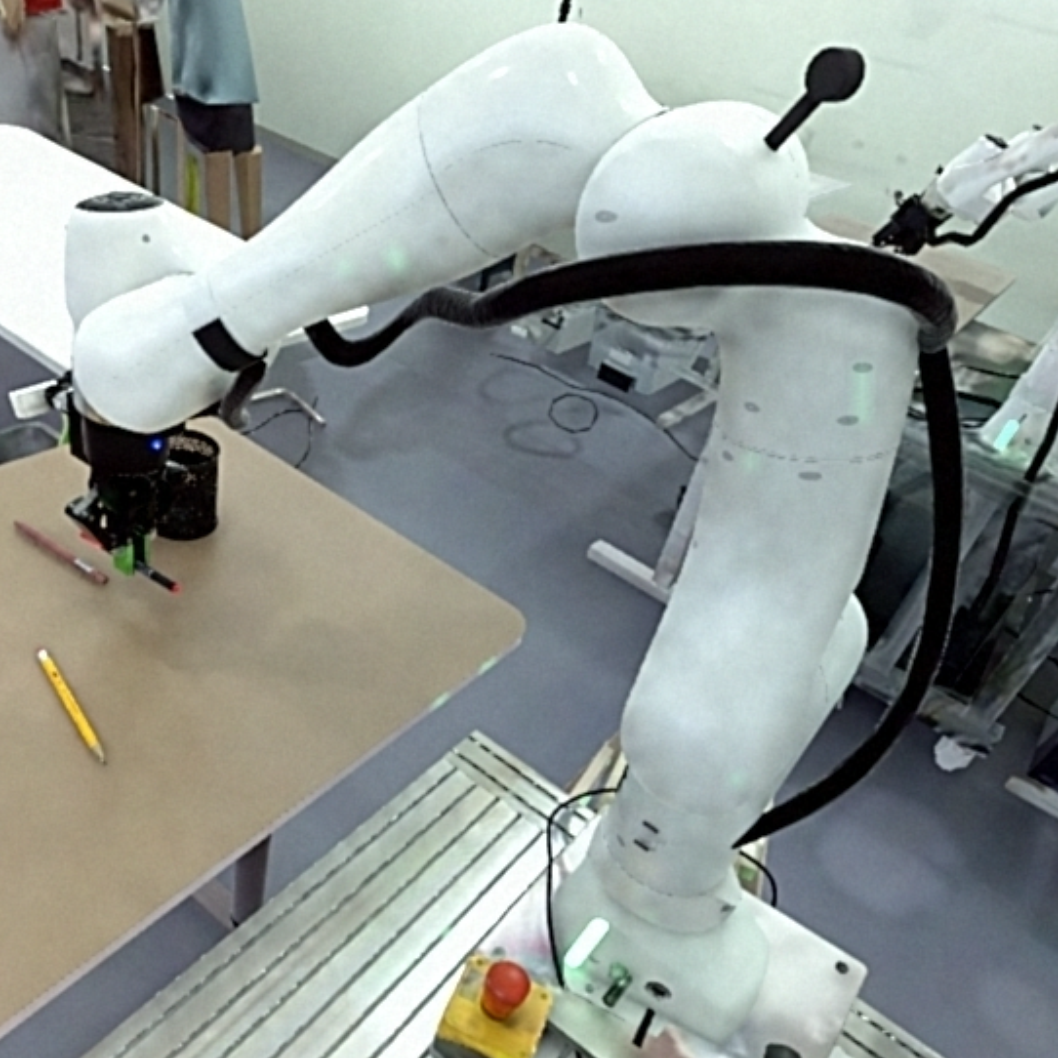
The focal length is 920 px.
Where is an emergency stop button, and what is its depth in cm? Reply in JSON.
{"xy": [512, 1008], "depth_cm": 73.1}
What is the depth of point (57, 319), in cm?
141.4
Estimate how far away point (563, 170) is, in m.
0.52
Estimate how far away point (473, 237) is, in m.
0.57
